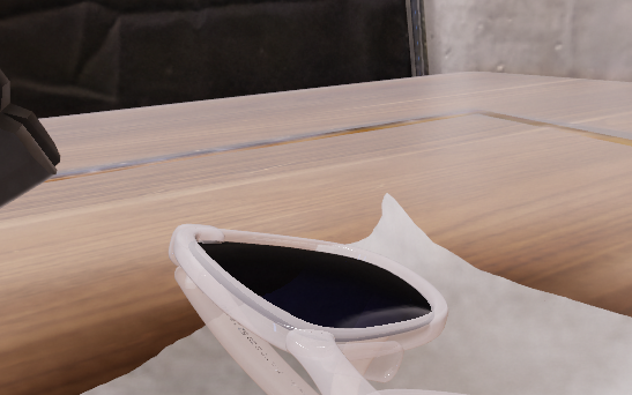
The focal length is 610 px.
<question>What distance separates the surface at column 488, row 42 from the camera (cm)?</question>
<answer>74.9 cm</answer>
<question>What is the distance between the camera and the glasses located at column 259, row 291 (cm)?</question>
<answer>10.0 cm</answer>
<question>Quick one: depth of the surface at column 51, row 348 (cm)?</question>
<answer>15.5 cm</answer>
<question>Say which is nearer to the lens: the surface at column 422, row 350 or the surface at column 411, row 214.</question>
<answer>the surface at column 422, row 350</answer>
